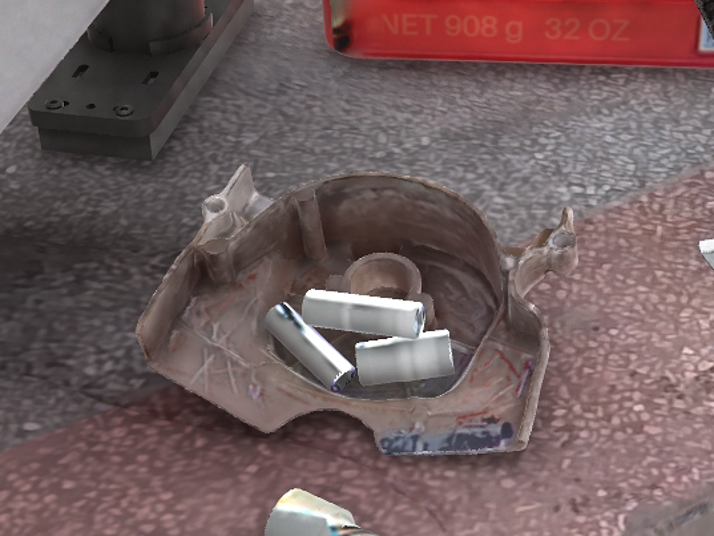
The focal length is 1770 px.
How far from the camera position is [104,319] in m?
0.81

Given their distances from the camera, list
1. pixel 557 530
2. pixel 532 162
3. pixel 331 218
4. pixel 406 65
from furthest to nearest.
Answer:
pixel 406 65 > pixel 532 162 > pixel 331 218 > pixel 557 530

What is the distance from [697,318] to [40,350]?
297 millimetres

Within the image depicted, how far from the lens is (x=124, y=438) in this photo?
744 mm

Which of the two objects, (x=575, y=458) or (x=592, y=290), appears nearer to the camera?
(x=575, y=458)

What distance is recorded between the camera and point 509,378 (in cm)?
73.3

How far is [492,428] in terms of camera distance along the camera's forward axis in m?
0.72

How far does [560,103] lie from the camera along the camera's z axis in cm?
96.4

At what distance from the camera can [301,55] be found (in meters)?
1.02

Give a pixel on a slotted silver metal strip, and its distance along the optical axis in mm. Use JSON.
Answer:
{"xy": [710, 246], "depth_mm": 837}

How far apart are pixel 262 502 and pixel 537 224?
0.23 metres

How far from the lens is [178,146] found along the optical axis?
0.94 m

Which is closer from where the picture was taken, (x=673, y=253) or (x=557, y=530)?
(x=557, y=530)

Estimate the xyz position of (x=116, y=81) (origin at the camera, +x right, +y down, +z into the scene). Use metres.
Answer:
(-0.128, -0.099, 0.941)

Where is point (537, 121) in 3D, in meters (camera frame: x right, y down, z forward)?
(0.097, -0.079, 0.948)

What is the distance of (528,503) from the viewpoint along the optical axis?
699mm

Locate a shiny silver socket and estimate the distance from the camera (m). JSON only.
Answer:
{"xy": [366, 315], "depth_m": 0.742}

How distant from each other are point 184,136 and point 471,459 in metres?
0.31

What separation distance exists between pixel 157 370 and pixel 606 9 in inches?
14.16
